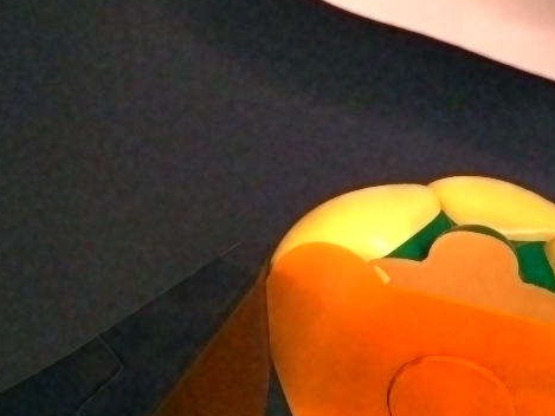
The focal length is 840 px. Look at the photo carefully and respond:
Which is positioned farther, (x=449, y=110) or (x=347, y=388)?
(x=449, y=110)

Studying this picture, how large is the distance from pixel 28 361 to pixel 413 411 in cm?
13.7

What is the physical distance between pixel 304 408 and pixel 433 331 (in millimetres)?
23

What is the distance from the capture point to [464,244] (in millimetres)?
91

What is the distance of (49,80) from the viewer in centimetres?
19.9

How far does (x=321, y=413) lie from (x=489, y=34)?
80 millimetres

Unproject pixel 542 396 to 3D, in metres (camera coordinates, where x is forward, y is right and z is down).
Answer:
(0.096, 0.031, 0.022)

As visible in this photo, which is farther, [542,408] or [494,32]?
[494,32]

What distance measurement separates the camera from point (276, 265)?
0.101 meters

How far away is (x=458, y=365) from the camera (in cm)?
9.7

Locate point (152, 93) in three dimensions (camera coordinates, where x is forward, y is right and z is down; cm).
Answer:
(19.7, -2.9, -2.6)

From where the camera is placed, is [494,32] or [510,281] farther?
[494,32]

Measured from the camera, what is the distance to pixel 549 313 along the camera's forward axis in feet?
0.299

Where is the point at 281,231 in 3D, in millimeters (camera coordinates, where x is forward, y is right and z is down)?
(200, 1, 6)

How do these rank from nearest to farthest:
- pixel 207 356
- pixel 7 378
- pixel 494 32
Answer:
pixel 207 356 → pixel 494 32 → pixel 7 378

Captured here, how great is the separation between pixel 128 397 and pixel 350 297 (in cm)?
3.8

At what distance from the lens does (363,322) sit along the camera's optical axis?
0.100 m

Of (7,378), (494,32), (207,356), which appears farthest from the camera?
(7,378)

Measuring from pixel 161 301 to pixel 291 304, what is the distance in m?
0.020

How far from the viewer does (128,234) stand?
0.671 feet

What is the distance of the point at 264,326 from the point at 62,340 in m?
0.123

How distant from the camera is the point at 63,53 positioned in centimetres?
19.7

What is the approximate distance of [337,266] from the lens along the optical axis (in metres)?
0.098
